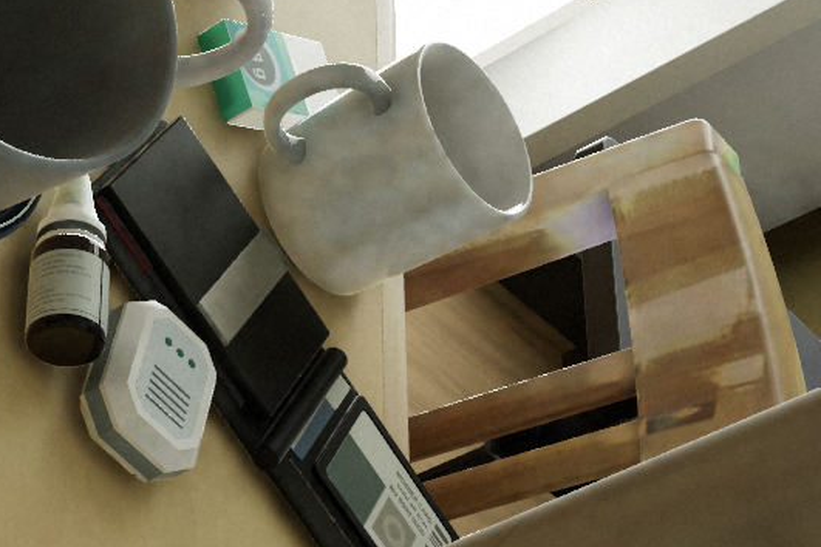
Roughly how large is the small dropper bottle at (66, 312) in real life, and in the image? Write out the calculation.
Actual size ≈ 4.4 cm
Edge pixels: (63, 367), (72, 233)
Size in the image = √((72 - 63)² + (367 - 233)²) = 134 px
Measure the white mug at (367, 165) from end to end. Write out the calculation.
Actual size ≈ 10.8 cm
Edge pixels: (266, 212), (505, 103)
Size in the image = √((505 - 266)² + (212 - 103)²) = 263 px
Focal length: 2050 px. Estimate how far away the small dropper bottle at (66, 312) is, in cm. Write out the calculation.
Depth = focal length × actual size / size in the image = 2050 × 4.4 / 134 = 67.3 cm
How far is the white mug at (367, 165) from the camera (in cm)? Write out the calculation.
Depth = focal length × actual size / size in the image = 2050 × 10.8 / 263 = 84.2 cm
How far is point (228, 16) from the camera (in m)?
0.85
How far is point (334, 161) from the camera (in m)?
0.79
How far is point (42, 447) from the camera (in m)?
0.66
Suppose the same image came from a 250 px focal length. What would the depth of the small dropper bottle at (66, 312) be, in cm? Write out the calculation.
Depth = focal length × actual size / size in the image = 250 × 4.4 / 134 = 8.2 cm
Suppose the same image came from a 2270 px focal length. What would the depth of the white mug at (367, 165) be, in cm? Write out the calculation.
Depth = focal length × actual size / size in the image = 2270 × 10.8 / 263 = 93.2 cm
